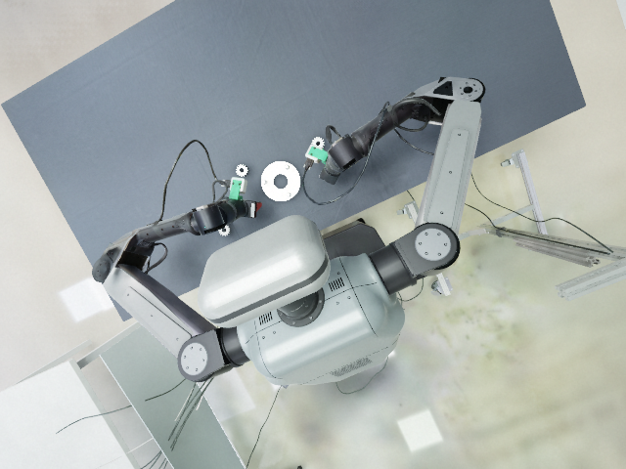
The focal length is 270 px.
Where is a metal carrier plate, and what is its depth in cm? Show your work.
Pixel: (292, 182)
Endpoints: (280, 161), (280, 201)
Apparent size = 201 - 161 = 40 px
Physical size ≈ 13.5 cm
Depth = focal length · physical size / apparent size = 270 · 13.5 / 40 = 91.1 cm
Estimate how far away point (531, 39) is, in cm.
86.5
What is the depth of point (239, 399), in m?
2.088
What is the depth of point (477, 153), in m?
0.919
